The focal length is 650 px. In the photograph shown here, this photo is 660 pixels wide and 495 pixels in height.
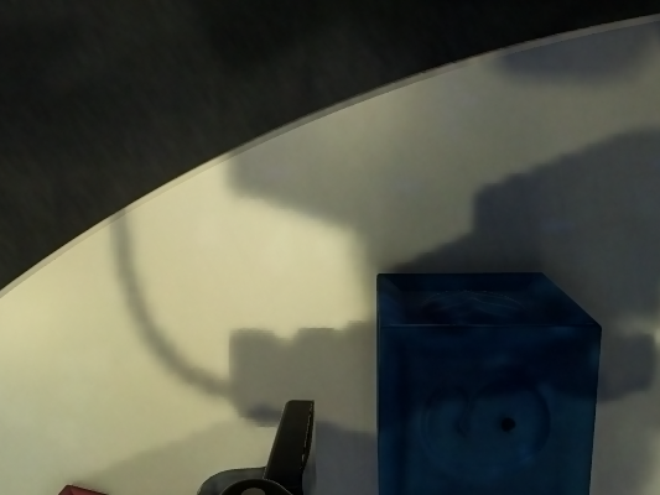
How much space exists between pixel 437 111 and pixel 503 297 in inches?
2.37

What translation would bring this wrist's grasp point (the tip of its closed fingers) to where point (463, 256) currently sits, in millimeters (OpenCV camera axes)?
(3, -39, 45)

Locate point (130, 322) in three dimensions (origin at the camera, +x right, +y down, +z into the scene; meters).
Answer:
(-0.066, 0.025, 0.219)

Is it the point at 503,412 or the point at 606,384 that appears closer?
the point at 503,412

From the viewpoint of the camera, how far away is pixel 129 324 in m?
0.22

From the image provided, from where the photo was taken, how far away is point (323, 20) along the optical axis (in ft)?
2.96

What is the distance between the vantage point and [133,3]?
913mm

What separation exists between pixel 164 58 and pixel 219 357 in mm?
792

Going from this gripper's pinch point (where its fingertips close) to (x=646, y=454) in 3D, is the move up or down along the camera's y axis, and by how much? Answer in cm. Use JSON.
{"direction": "down", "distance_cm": 2.8}

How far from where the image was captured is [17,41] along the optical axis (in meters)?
0.93

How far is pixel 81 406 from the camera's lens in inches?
8.90

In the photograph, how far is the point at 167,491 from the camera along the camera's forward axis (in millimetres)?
231

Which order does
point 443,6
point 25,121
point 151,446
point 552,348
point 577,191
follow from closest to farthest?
point 552,348 → point 577,191 → point 151,446 → point 443,6 → point 25,121

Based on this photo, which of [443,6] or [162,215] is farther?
[443,6]

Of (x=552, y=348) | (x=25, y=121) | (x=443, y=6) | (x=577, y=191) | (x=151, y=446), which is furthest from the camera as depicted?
(x=25, y=121)

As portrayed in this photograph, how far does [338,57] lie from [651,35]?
75.1 cm

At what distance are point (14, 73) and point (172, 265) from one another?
86.7 centimetres

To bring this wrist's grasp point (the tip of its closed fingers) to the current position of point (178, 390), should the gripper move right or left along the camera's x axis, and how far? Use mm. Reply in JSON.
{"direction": "left", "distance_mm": 91}

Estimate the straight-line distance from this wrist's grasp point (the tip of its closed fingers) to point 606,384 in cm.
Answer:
7.3

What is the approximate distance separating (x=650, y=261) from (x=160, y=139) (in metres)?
0.83

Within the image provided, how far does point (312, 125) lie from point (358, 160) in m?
0.02

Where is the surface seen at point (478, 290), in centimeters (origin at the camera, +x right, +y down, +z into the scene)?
(4.6, 1.3, 20.1)

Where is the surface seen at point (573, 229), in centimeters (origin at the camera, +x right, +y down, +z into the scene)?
(7.8, -0.6, 20.4)

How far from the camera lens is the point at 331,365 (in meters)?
0.22

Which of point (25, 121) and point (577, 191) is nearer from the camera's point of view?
point (577, 191)

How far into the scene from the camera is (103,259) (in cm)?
21.5

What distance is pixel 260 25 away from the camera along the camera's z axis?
0.91 meters
